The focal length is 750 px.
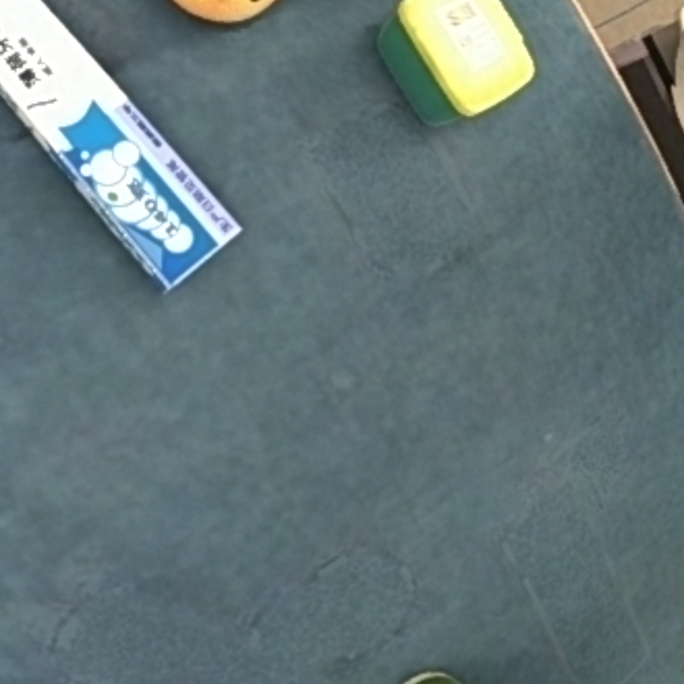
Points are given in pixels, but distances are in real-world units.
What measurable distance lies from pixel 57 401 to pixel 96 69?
20.5cm

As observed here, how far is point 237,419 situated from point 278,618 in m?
0.143

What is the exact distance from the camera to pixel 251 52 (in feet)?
1.574

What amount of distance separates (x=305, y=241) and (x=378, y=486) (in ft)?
0.570

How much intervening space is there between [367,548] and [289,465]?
8.5 centimetres

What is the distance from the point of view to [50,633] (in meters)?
0.440

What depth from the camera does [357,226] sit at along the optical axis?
19.97 inches

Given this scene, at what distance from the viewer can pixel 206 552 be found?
1.558ft

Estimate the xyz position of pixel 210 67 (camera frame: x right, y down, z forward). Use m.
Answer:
(-0.084, -0.181, 0.470)

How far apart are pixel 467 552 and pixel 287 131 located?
0.327 meters

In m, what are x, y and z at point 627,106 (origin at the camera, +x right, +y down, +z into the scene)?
(0.250, -0.191, 0.595)

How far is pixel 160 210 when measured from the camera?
425mm

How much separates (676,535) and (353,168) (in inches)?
16.91

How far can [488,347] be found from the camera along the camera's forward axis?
1.787 ft

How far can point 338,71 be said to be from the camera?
502 millimetres

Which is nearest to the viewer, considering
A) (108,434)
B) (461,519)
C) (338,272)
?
(108,434)

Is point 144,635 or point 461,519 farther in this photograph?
point 461,519

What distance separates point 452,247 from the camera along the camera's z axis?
1.750ft

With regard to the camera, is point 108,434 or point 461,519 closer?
point 108,434

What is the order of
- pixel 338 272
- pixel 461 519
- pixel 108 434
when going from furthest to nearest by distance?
pixel 461 519
pixel 338 272
pixel 108 434

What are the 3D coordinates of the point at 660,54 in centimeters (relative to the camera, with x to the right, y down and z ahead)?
(29.2, -24.1, 59.9)

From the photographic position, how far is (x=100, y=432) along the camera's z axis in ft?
1.476
